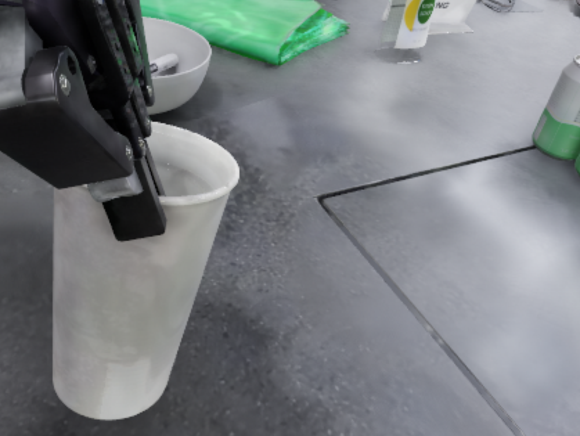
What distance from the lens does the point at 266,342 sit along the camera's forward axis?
41.5 cm

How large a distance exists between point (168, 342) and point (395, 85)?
60.6 cm

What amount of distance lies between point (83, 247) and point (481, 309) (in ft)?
1.136

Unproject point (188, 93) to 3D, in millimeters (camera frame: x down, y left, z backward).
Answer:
(-143, 116, -614)

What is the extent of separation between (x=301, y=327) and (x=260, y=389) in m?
0.063

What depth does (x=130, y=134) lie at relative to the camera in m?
0.199

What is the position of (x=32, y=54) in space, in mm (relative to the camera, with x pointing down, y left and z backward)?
(-45, 71, -147)

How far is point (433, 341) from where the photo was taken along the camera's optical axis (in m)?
0.441

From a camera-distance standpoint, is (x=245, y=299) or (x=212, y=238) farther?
(x=245, y=299)

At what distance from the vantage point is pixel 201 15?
824mm

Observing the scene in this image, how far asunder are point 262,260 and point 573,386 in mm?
259

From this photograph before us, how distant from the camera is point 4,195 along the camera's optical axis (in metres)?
0.492

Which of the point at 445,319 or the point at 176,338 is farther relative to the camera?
the point at 445,319

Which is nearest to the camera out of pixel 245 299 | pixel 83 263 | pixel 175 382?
pixel 83 263

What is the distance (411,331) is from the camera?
0.445 m

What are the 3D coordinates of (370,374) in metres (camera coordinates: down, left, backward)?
(0.112, -0.058, -0.408)

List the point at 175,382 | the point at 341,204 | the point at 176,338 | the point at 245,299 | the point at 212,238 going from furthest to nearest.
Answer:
the point at 341,204 > the point at 245,299 > the point at 175,382 > the point at 176,338 > the point at 212,238

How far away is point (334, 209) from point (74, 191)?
0.340 m

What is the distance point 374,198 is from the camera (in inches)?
22.53

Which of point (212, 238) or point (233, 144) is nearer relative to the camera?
point (212, 238)

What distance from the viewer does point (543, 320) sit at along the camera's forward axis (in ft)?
1.561

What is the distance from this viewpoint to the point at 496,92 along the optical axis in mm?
830

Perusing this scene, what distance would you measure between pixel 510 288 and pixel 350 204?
0.546ft
